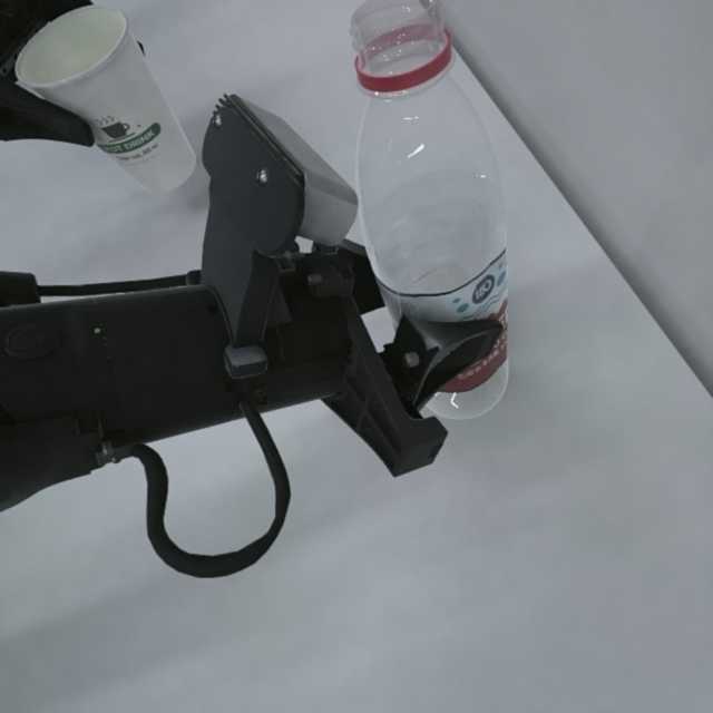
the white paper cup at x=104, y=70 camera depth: 31.5 cm
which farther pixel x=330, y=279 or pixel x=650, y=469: Pixel x=650, y=469
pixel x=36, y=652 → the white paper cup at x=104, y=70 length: 39.3 cm
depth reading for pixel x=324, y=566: 29.9 cm
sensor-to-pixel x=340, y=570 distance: 29.6 cm
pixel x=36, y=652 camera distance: 32.0 cm
